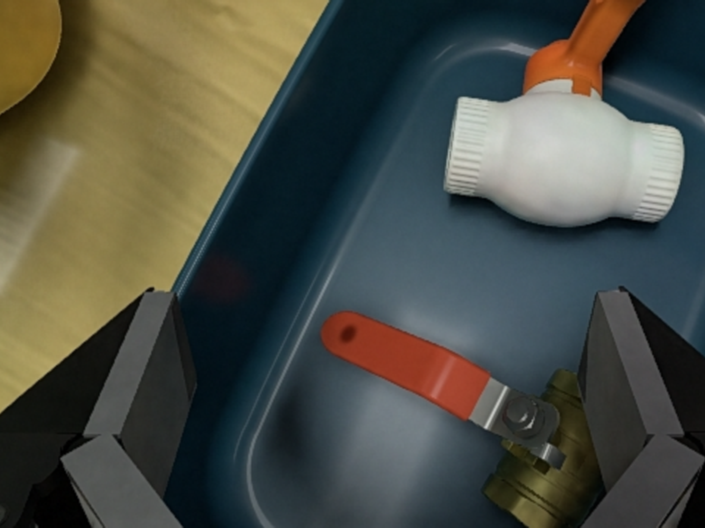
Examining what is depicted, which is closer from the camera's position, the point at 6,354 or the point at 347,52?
the point at 347,52

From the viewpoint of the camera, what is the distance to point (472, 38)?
0.274 metres

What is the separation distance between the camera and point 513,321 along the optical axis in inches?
9.77

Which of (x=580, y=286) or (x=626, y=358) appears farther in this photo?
(x=580, y=286)

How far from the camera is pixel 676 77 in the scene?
254 mm

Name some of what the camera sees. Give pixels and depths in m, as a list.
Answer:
- brass ball valve (536, 483): 0.206 m
- white plastic ball valve (594, 154): 0.214 m

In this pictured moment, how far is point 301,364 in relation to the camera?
0.836 feet

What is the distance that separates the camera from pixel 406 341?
22.7cm

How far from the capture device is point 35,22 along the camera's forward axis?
0.893 ft

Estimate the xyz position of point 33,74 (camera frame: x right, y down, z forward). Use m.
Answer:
(-0.123, -0.073, 0.283)

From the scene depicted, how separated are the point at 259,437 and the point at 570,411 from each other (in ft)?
0.351

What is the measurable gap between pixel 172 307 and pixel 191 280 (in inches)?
2.16

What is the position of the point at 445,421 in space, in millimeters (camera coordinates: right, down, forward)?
(32, 54, 243)

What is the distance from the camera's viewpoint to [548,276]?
0.250 meters

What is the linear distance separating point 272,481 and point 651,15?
0.205 metres

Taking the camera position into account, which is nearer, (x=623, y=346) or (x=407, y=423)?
(x=623, y=346)

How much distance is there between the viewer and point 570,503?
205 millimetres

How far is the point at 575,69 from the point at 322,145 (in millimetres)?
88
